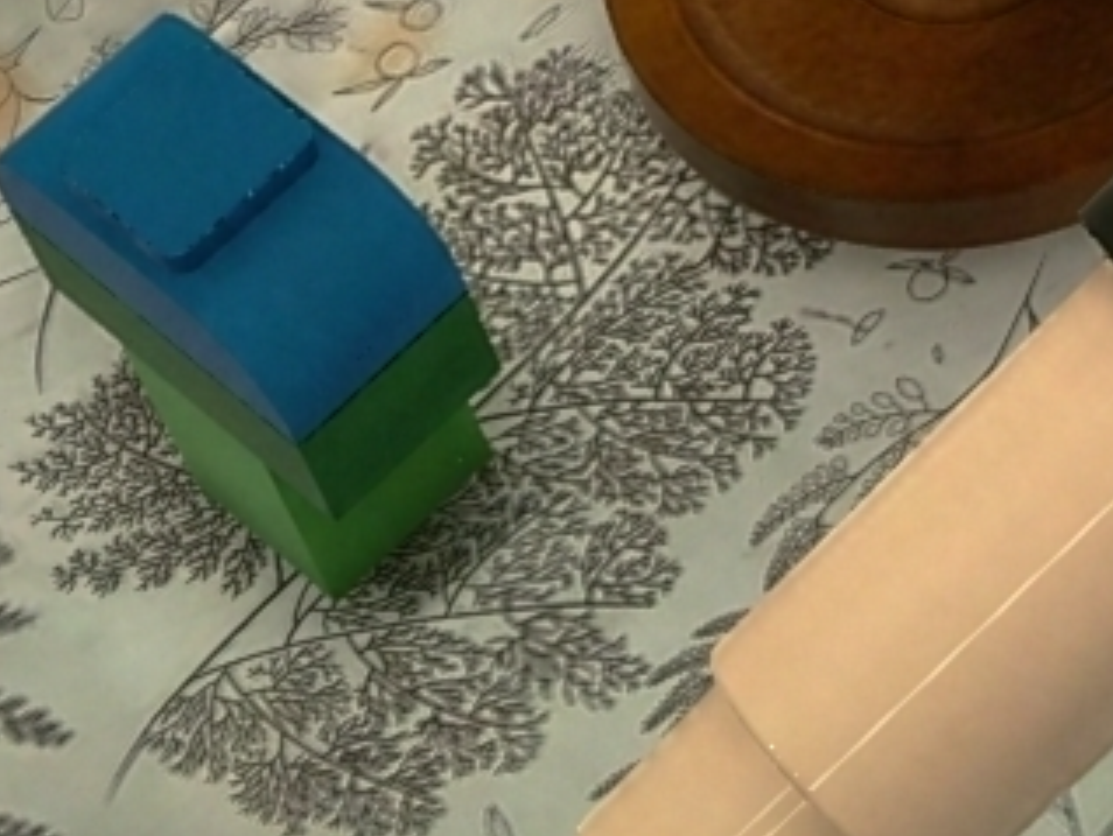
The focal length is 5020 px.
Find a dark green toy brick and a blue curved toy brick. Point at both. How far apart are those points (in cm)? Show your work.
Dark green toy brick: at (467, 348), depth ≈ 67.9 cm
Blue curved toy brick: at (211, 218), depth ≈ 65.7 cm
Gap across the image ≈ 3.7 cm
Depth gap = 67.9 - 65.7 = 2.2 cm
Total distance = √(gap across the image² + depth gap²) = √(3.7² + 2.2²) = 4.3 cm
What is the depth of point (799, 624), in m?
0.439
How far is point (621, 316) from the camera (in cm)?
73.7
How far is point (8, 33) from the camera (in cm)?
79.0
